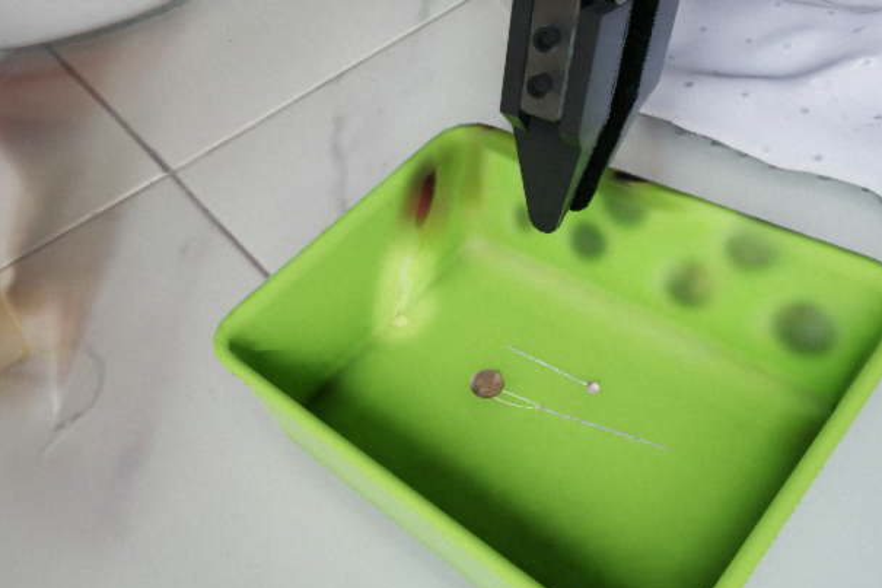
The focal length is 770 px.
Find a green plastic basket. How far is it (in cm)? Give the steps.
Position in the image: (752, 383)
Opposite edges: (349, 207), (797, 505)
Size in the image = √((797 − 349)² + (505 − 207)²) = 538 px
Physical size ≈ 15.1 cm
Distance from the camera = focal length × physical size ÷ size in the image = 770 × 15.1 ÷ 538 = 21.6 cm
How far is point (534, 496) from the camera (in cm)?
22.7
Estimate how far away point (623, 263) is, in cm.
25.3
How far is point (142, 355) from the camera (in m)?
0.31
